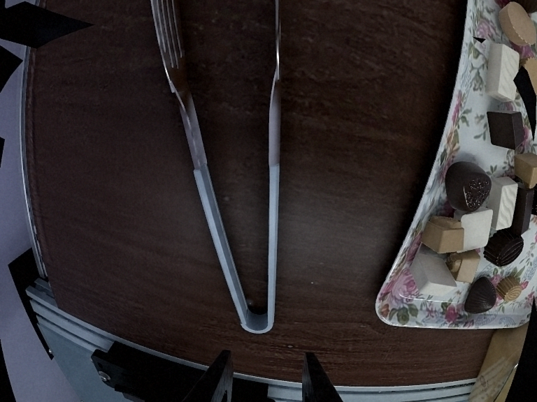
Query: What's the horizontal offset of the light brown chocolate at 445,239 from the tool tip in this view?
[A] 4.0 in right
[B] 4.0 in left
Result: A
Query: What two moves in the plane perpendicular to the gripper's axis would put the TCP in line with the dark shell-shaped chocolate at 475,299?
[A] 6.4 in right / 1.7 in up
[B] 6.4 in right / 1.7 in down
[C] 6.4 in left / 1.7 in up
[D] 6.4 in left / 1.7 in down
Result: B
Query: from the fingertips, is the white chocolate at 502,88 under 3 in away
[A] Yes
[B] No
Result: B
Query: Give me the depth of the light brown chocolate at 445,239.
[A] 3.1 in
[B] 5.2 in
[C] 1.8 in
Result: B
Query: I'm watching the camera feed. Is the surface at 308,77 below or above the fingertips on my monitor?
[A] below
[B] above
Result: B
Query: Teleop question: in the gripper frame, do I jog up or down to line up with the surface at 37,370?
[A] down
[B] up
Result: A
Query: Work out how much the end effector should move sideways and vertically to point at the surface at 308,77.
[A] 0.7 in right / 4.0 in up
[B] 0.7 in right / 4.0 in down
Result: A
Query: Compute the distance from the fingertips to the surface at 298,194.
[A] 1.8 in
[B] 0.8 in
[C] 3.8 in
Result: C
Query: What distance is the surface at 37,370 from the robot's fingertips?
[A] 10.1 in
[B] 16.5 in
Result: B
